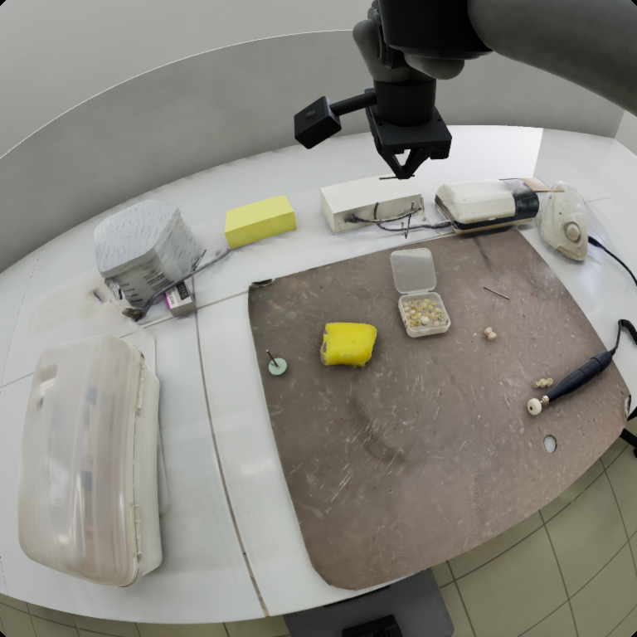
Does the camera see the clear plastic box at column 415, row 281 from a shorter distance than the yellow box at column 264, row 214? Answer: Yes
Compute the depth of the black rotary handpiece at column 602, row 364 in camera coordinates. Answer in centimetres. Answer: Approximately 30.0 cm
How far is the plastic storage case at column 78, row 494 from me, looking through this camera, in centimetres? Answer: Approximately 18.6 cm
